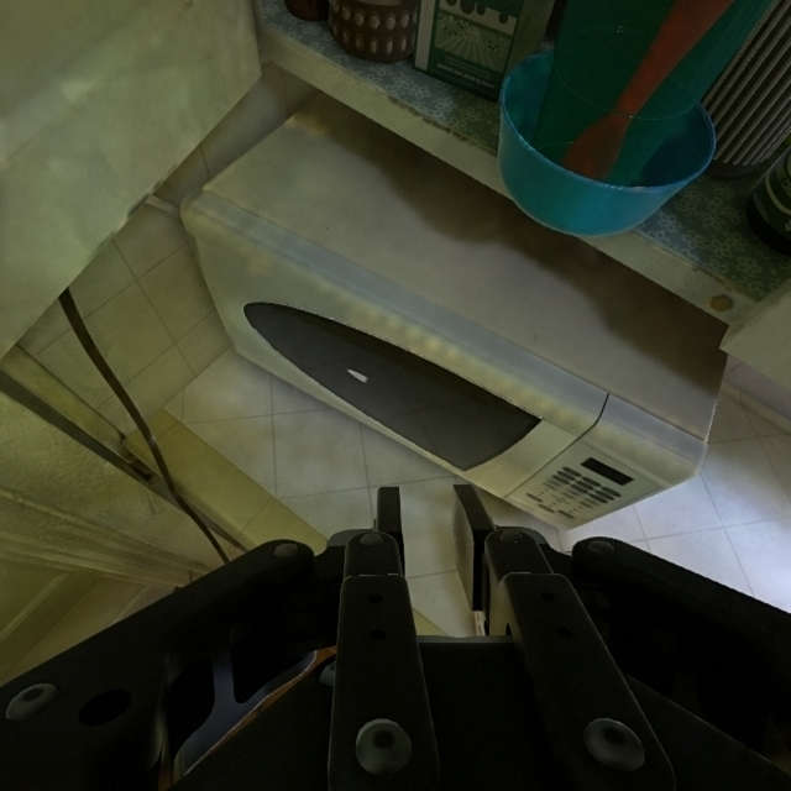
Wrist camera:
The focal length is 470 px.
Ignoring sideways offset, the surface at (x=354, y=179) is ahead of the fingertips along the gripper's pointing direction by 30.3 centimeters.
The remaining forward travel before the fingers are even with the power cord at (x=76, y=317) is 16.7 centimeters.
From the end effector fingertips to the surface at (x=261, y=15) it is 37.8 centimeters.
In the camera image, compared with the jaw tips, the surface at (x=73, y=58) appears higher.
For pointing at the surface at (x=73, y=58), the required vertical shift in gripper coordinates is up.
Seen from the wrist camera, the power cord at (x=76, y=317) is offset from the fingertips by 21.8 centimeters left.
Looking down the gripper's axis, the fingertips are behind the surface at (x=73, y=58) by 9.9 centimeters.
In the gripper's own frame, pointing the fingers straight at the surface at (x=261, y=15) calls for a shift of 10.6 centimeters left and 28.0 centimeters up.
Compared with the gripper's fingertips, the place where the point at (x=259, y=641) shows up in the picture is lower.
